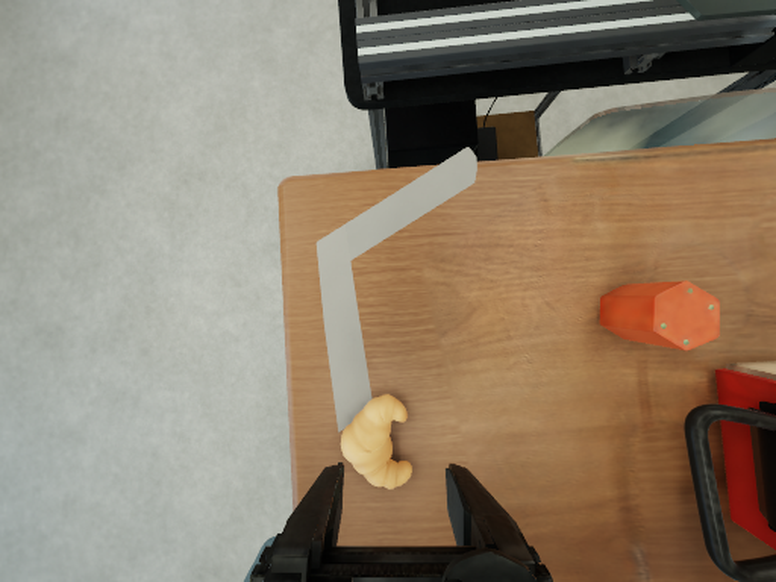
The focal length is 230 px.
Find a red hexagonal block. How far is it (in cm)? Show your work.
Location: (697, 319)
Edge pixels: (660, 281), (660, 345)
Span in the image = 345 - 281 = 64 px
Physical span ~ 4.2 cm
Depth = focal length * physical span / span in the image = 230 * 4.2 / 64 = 15.1 cm
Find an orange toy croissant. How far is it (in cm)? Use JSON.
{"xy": [375, 446], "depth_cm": 16.3}
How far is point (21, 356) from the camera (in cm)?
90.3
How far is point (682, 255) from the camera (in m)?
0.181
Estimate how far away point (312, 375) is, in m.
0.187
